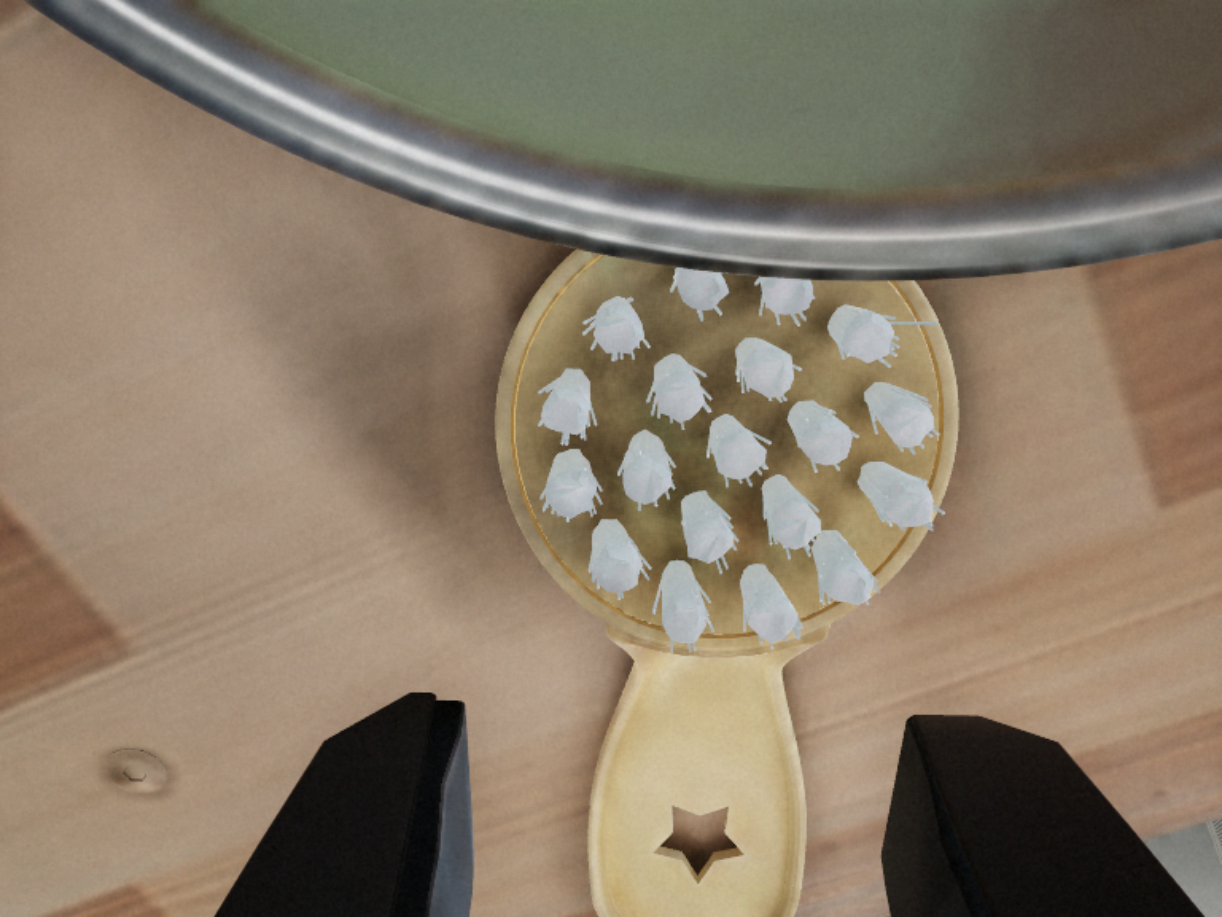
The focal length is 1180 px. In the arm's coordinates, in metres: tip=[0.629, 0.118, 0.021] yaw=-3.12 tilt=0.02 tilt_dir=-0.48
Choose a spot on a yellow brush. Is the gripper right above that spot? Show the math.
Yellow brush: at (678, 500)
Spot straight below the gripper: (675, 663)
Gap right in the image ≈ -0.001 m
Gap up in the image ≈ 0.025 m
Image right, in the arm's axes = (cos(yaw), sin(yaw)) = (cos(-3.12), sin(-3.12)) = (-1.000, -0.022)
Image up, in the arm's axes = (-sin(yaw), cos(yaw)) = (0.022, -1.000)
Move = gap right × image right + gap up × image up = -0.001 × (-1.000, -0.022) + 0.025 × (0.022, -1.000) = (0.002, -0.025) m
New position = tip + move = (0.629, 0.118) + (0.002, -0.025) = (0.631, 0.093) m
Length of the move = √(0.002² + (-0.025)²) = 0.025 m
Lined up (within 0.02 m)? 0.025 ≥ 0.02, so no
